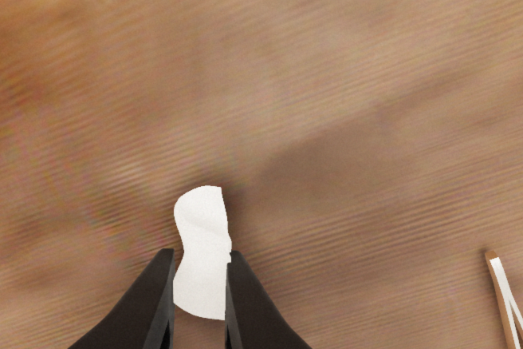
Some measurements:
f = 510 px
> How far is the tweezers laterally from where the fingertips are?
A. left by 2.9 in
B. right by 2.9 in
B.
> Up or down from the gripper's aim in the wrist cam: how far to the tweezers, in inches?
down by 0.6 in
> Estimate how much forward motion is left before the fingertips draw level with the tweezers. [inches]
0.2 in
